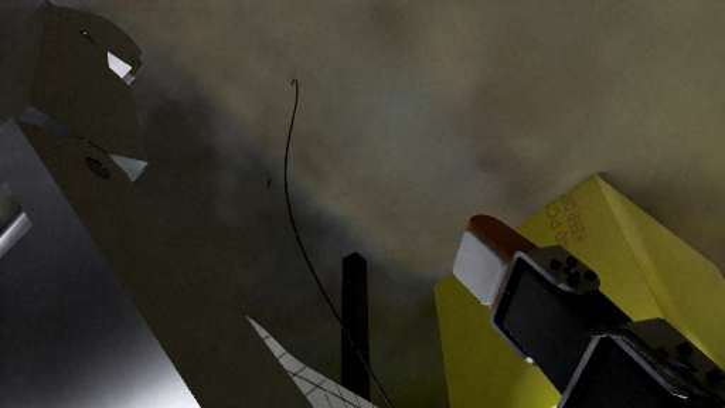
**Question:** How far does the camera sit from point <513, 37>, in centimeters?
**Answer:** Approximately 101.7 centimeters

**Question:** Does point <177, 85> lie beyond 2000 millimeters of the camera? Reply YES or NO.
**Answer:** NO

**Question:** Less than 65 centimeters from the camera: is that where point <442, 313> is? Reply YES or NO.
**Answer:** NO

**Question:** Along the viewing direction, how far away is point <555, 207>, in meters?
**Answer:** Approximately 1.312 meters

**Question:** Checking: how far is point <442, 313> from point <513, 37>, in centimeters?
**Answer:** Approximately 78.5 centimeters

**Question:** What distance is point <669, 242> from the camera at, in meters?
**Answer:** Approximately 1.330 meters

